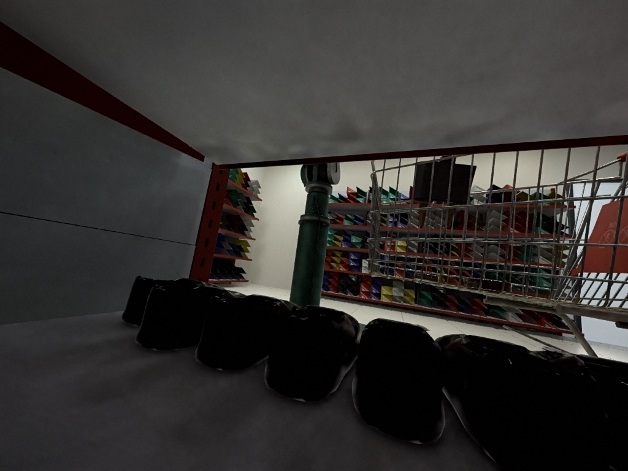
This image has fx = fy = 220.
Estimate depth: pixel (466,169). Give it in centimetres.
53.6 cm
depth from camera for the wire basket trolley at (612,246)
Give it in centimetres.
32.2 cm
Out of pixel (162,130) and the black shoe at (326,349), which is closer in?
the black shoe at (326,349)
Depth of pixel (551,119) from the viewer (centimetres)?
27.1 cm
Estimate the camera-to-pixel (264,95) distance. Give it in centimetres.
29.2 cm
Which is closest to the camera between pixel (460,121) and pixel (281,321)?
pixel (281,321)
